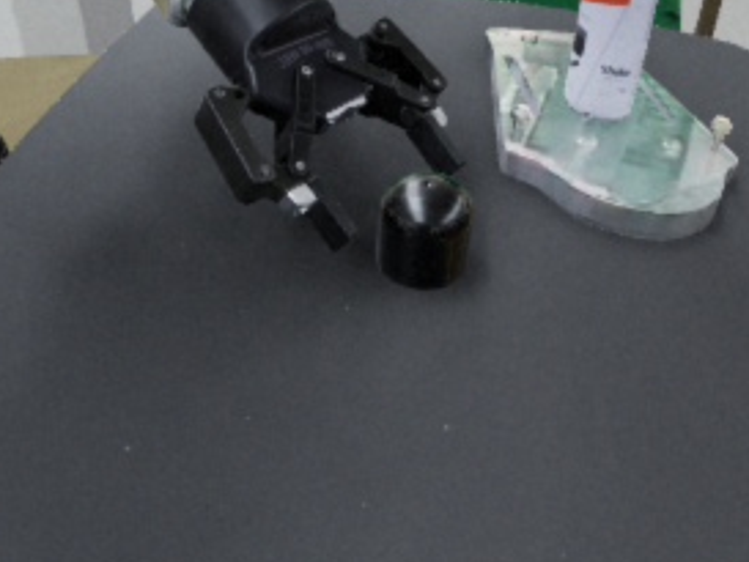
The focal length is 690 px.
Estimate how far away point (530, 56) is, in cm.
52.7
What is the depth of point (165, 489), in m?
0.30
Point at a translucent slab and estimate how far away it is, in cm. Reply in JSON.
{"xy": [555, 152], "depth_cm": 43.9}
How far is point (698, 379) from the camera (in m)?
0.34
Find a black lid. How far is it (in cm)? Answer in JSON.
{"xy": [410, 245], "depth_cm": 36.0}
